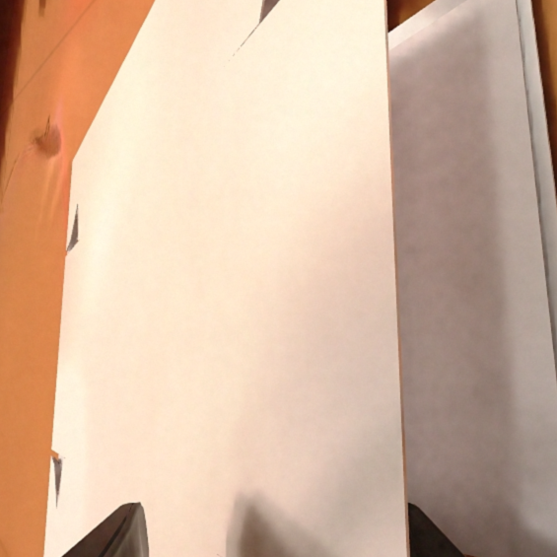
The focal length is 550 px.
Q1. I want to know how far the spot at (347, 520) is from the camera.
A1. The spot at (347, 520) sits about 0.077 metres away.

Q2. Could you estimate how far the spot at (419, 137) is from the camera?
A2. About 0.122 metres.

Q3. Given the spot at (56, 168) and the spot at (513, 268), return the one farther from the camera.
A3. I think the spot at (56, 168).

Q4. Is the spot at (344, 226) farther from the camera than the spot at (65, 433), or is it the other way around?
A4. I'd go with the spot at (65, 433).

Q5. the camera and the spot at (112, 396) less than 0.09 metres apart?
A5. No

